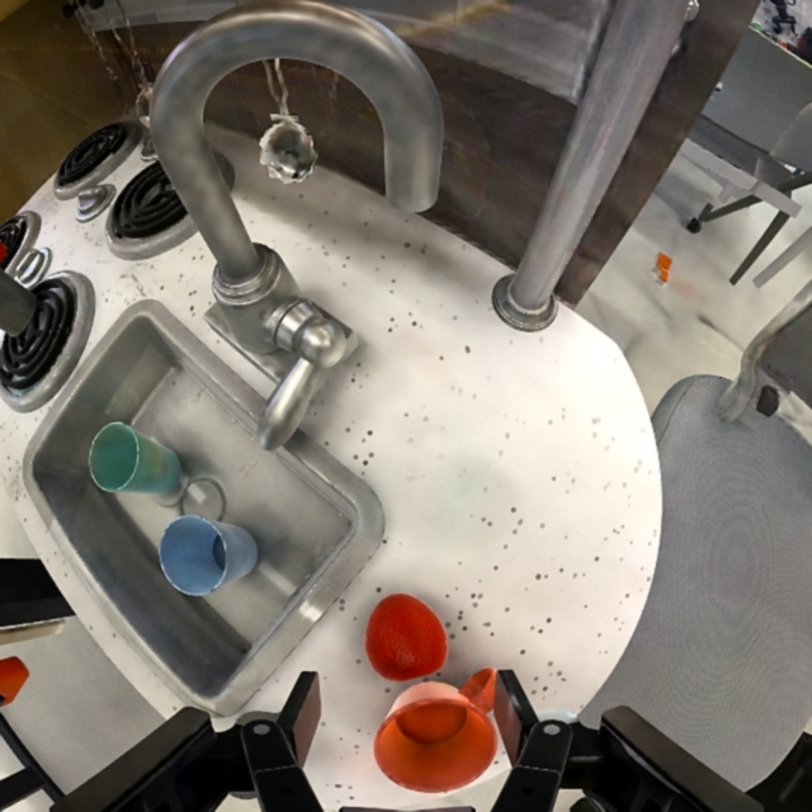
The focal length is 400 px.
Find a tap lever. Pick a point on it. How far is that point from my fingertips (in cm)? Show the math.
Where the fingertips would meet: pixel (406, 687), depth ~ 12.8 cm
Tap lever: pixel (319, 339), depth ~ 18.5 cm
Ahead = object depth - fingertip depth = 18.5 - 12.8 = 5.7 cm
Right of the fingertips ~ -4.1 cm
Down from the fingertips ~ -13.9 cm
Total distance = sqrt(ahead**2 + right**2 + down**2) = sqrt(5.7**2 + (-4.1)**2 + (-13.9)**2) = 15.6 cm
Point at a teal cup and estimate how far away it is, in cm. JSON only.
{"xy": [130, 461], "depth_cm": 26.2}
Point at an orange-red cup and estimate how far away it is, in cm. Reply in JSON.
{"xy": [462, 746], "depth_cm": 15.9}
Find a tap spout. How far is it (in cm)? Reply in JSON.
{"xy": [189, 84], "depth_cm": 7.4}
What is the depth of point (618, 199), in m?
0.16
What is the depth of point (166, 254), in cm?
26.8
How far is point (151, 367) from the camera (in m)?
0.29
